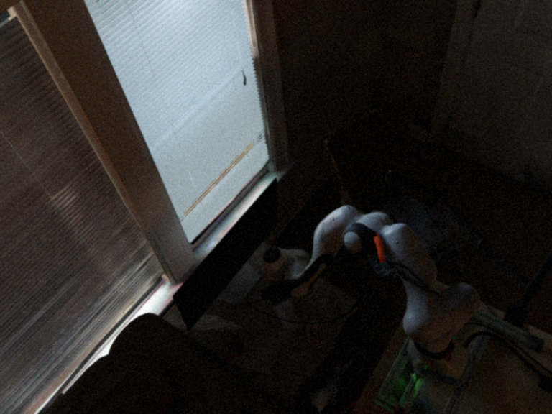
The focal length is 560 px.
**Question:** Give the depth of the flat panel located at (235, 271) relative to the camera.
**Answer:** Roughly 7.6 ft.

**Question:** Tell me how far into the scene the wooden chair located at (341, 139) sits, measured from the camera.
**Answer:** Around 8.0 ft.

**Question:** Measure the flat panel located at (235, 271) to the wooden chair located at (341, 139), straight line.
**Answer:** I get 2.4 ft.

